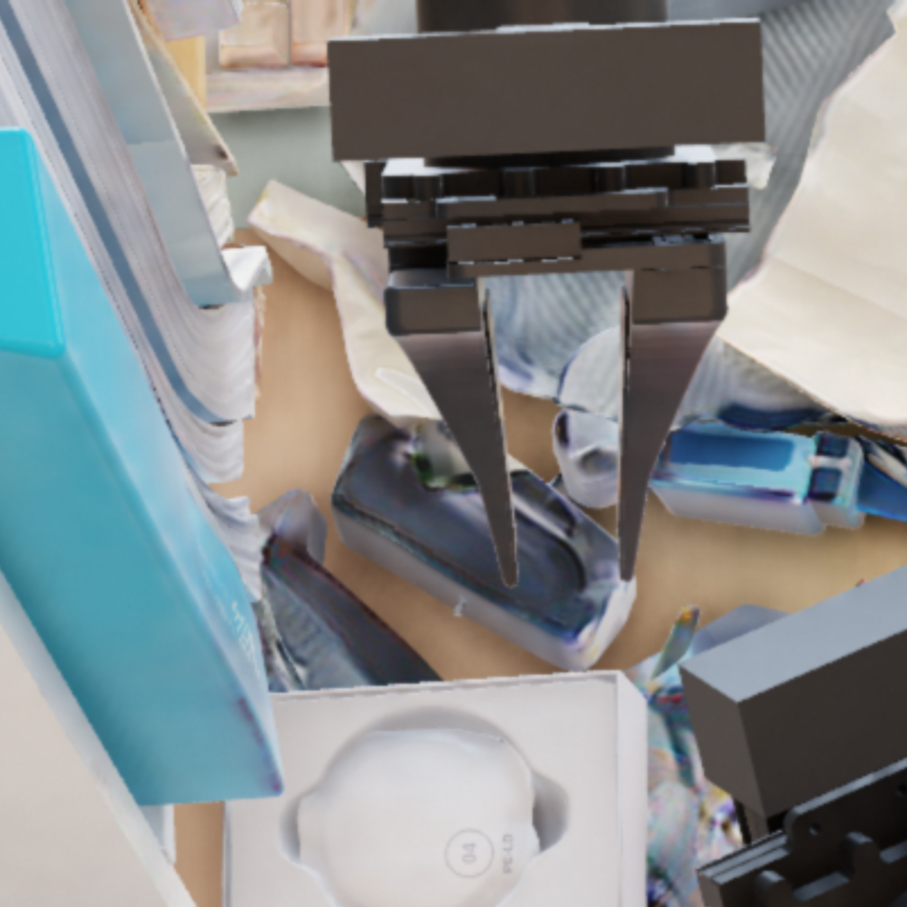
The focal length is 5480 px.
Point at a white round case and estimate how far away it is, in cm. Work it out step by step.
Location: (434, 802)
Endpoints: (300, 841), (532, 826)
Span in pixels = √((532 − 300)² + (841 − 826)²) = 232 px
Real span ≈ 6.1 cm
Depth = focal length × real span / span in pixels = 5480 × 6.1 / 232 = 144.1 cm
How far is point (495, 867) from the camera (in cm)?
138.7
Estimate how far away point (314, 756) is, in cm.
140.5
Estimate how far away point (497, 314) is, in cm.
146.0
